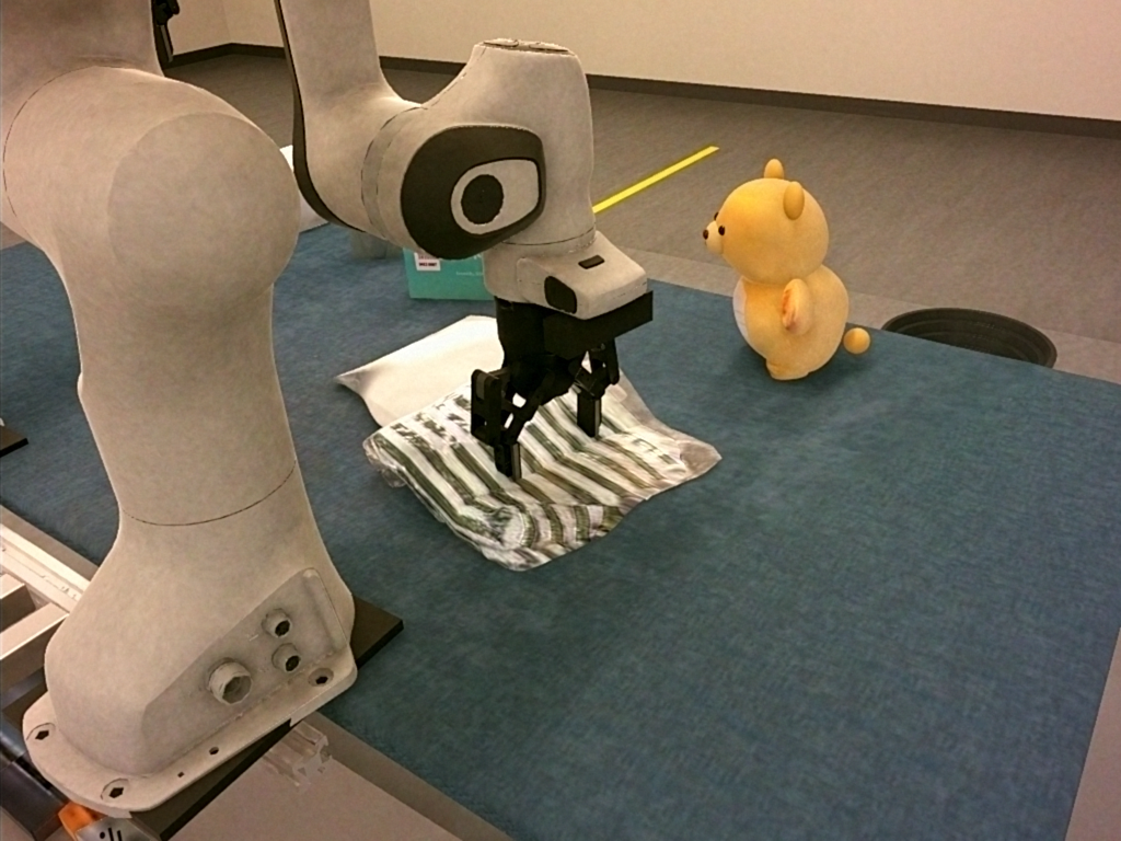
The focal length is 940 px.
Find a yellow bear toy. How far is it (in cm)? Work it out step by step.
Position in the image: (759, 230)
Opposite edges: (746, 182), (818, 367)
Apparent size = sqrt((818 - 746)^2 + (367 - 182)^2) = 199 px
Physical size ≈ 19.8 cm
Distance = focal length * physical size / apparent size = 940 * 19.8 / 199 = 93.5 cm
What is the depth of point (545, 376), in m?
0.75
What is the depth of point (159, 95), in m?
0.42
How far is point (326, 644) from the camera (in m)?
0.63
